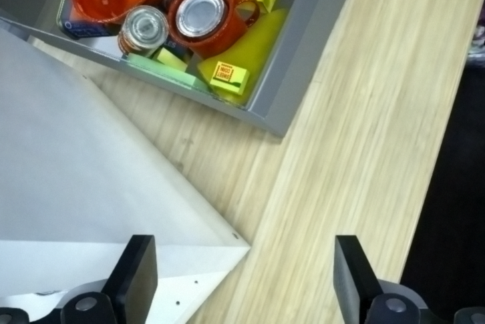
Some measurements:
(1) lateral delta fingertips to the red mug @ (233, 22)
Use a full sentence.
Solution: To be in line with the red mug @ (233, 22), the fingertips should slide 2.3 centimetres to the left.
(2) how far should the hand go to the side and up or down to be in front of the red can @ (144, 37)
Use a full sentence.
Solution: Before approaching the red can @ (144, 37), the arm must first move 13.5 centimetres to the left and 8.4 centimetres up.
(3) Please state the horizontal and vertical adjustment that aligns the gripper's axis with the surface at (241, 264). Use a full sentence.
Solution: To aim the arm at the surface at (241, 264), jog it 1.2 centimetres to the left and 17.9 centimetres down.
(4) Does the end effector have to travel left to line up with the surface at (43, 173)? Yes or no?
Solution: Yes.
(5) What's the approach distance from the fingertips to the red can @ (144, 37)? Use a full sentence.
Solution: Projected onto the approach axis, the distance from the fingertips to the red can @ (144, 37) comes to 37.0 centimetres.
(6) In the gripper frame, how far must I translate up or down so I'm aligned with the red mug @ (233, 22)? Use a full sentence.
Solution: In the tool frame, the up-or-down offset from the tool line to the red mug @ (233, 22) is 10.2 centimetres up.
